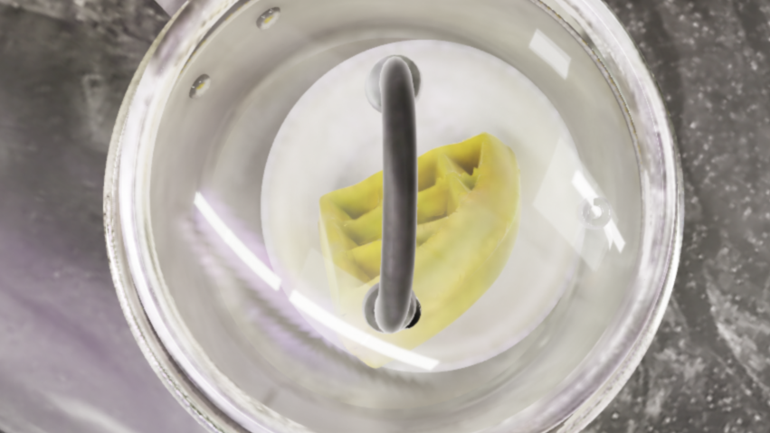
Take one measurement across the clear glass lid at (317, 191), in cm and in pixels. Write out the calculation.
Real size ≈ 16.8 cm
Edge pixels: (119, 191), (677, 191)
Size in the image = 677 − 119 = 558 px
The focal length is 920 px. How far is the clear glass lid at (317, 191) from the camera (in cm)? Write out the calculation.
Depth = focal length × real size / size in the image = 920 × 16.8 / 558 = 27.7 cm
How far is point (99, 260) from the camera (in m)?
0.38
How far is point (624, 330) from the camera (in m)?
0.28
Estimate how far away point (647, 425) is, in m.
0.39
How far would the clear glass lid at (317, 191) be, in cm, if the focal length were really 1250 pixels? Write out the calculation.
Depth = focal length × real size / size in the image = 1250 × 16.8 / 558 = 37.6 cm
